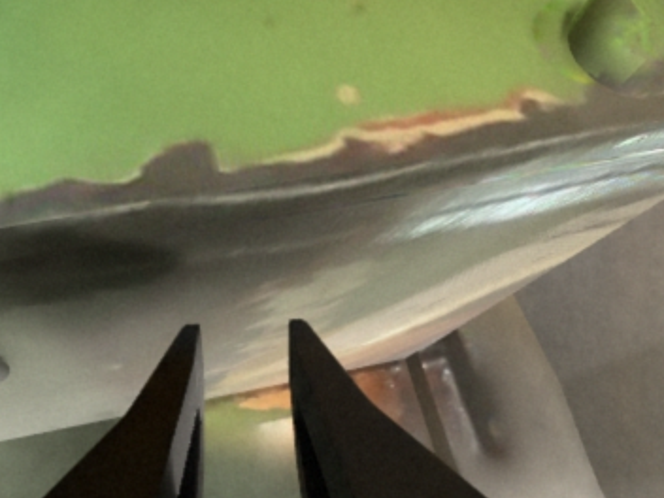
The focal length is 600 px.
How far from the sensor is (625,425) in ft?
1.04

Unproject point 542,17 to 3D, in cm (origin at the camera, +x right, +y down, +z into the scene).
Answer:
(3.7, -4.5, 12.0)

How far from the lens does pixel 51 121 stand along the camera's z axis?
0.303 ft

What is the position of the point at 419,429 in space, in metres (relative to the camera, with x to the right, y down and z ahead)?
(0.041, 0.100, 0.370)

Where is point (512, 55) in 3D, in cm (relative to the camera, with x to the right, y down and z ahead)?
(3.0, -3.7, 11.5)

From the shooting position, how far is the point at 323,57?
0.351 ft

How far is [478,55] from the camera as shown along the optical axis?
114 millimetres

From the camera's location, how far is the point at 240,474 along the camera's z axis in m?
0.34

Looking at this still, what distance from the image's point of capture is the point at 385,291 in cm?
19.6

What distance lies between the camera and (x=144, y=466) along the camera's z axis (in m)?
0.07

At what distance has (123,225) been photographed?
0.10m

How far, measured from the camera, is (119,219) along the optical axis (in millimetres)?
93
